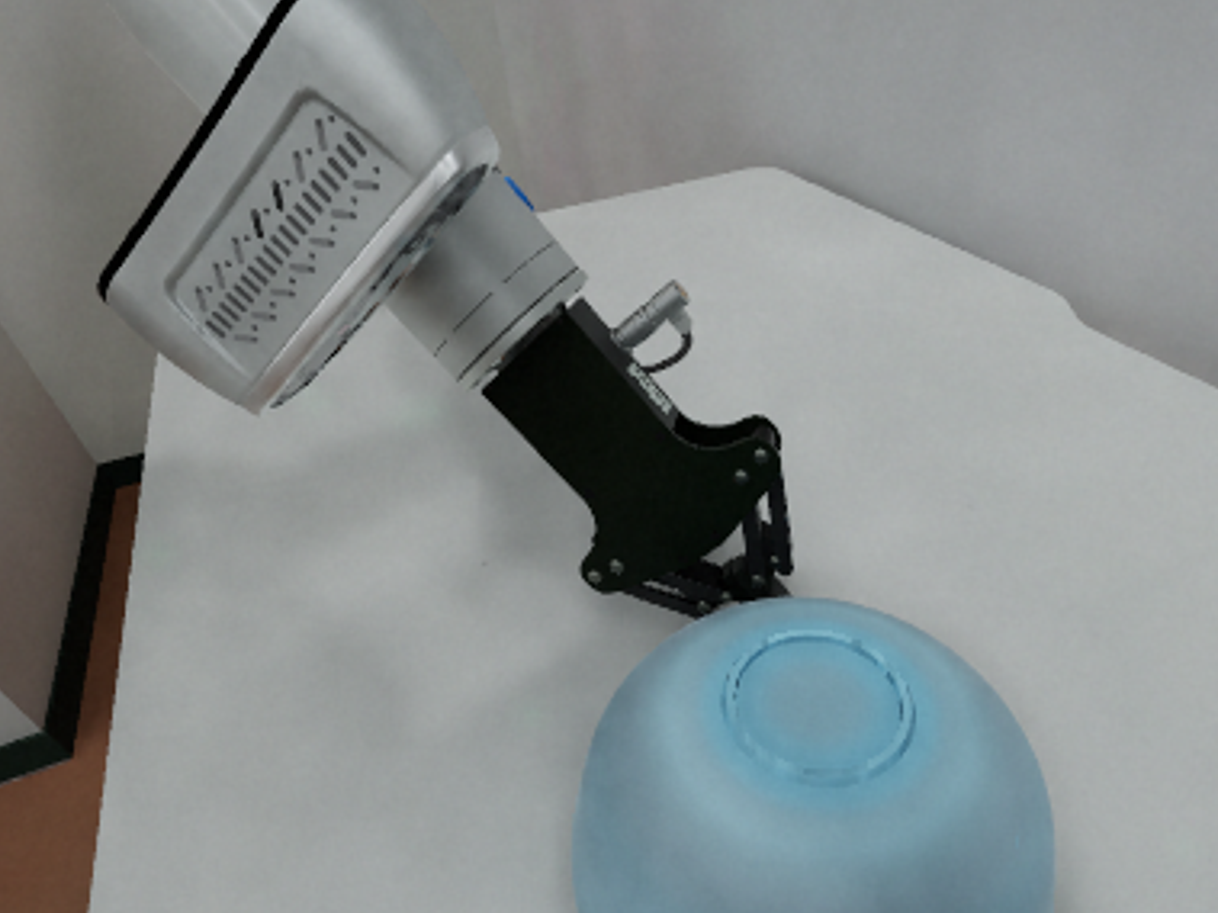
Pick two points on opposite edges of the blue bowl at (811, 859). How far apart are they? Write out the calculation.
Actual size ≈ 12.7 cm
Edge pixels: (572, 856), (1057, 856)
Apparent size = 1057 - 572 = 485 px
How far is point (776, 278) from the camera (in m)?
0.582
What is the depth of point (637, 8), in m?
0.962
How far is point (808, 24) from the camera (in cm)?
67.9
